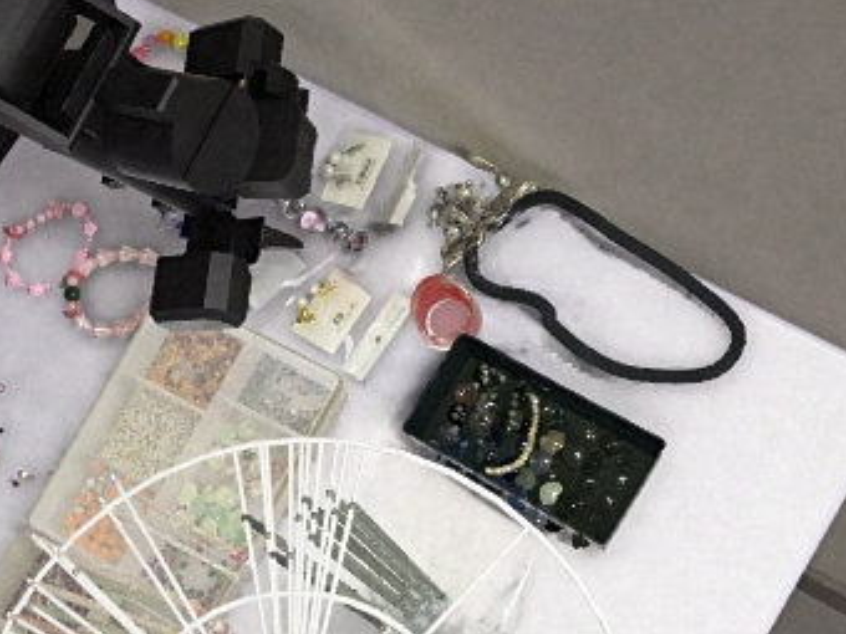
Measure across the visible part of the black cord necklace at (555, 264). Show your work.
Actual size: about 21.7 cm
Opposite edges: (433, 189), (726, 370)
Size in the image = sqrt((726 - 433)^2 + (370 - 189)^2) = 344 px
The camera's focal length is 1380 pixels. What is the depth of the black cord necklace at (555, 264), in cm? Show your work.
Distance from the camera = focal length * actual size / size in the image = 1380 * 21.7 / 344 = 87.1 cm
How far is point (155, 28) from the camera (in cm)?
97.3
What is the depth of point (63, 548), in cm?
54.8
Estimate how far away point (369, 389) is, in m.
0.88
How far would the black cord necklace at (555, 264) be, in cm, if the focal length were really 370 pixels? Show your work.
Distance from the camera = focal length * actual size / size in the image = 370 * 21.7 / 344 = 23.3 cm
